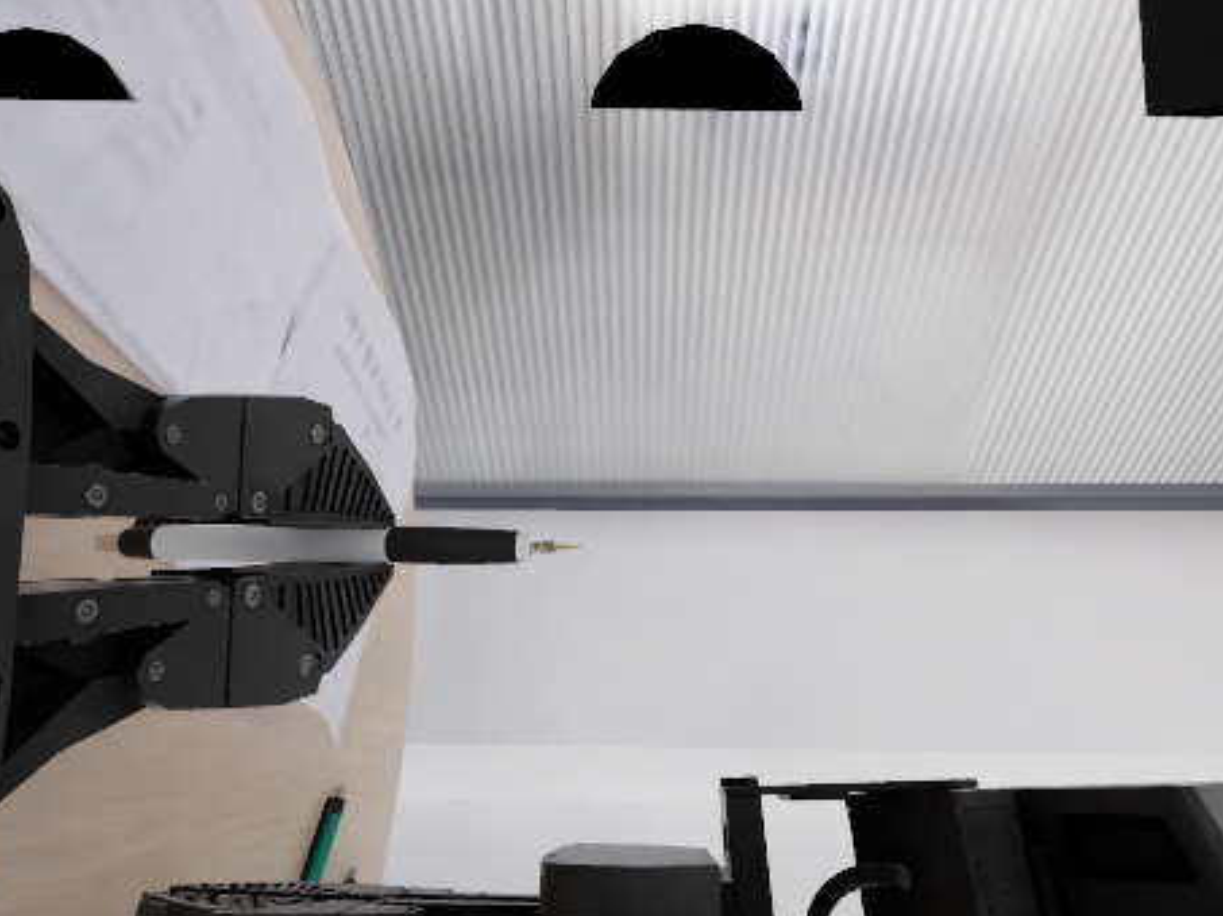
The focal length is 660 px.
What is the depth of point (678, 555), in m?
1.303
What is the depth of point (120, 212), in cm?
26.9
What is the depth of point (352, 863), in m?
0.487
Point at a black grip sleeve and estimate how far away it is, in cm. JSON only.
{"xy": [465, 544], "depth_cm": 18.9}
